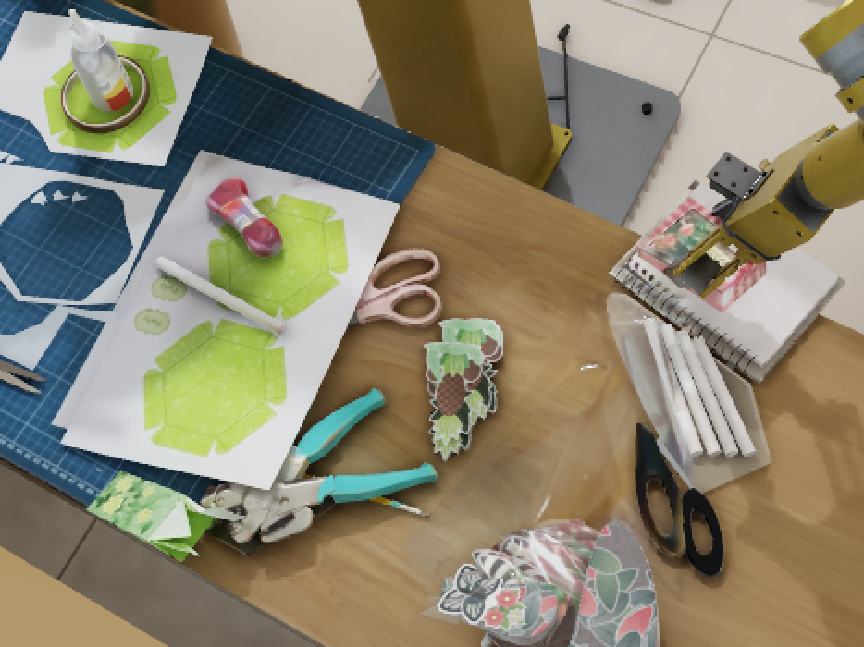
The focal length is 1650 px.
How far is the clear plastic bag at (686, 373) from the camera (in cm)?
147.6
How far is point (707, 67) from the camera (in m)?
2.475
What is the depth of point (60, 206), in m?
1.585
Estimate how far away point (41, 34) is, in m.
1.686
